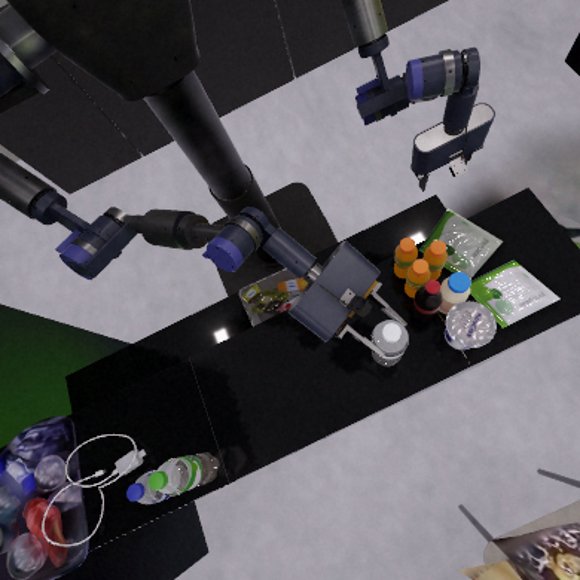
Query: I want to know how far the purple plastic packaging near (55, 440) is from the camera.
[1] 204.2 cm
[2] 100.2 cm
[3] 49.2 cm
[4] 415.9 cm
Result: 2
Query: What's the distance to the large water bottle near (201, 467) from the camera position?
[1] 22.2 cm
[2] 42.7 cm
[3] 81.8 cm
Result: 3
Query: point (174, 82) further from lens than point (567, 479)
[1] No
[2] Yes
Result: 1
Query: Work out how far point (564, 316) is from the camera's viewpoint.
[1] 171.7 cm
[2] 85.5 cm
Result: 2
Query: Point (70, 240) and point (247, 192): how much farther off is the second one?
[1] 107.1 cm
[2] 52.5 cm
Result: 2
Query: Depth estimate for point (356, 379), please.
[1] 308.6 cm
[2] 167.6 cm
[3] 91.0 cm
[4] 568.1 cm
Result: 3
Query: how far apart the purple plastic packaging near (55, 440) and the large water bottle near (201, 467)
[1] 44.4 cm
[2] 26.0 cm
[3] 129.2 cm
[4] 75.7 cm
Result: 1
